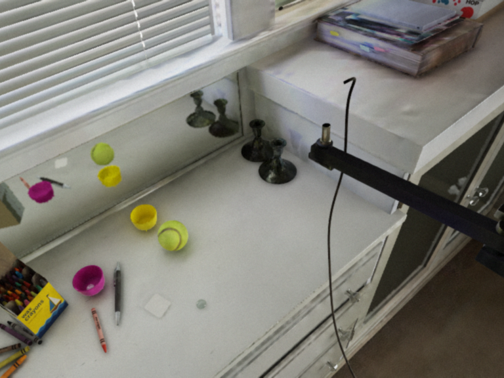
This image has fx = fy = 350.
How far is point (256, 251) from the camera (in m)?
0.721
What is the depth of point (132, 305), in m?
0.669
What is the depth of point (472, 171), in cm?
103.5
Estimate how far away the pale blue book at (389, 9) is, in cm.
78.9
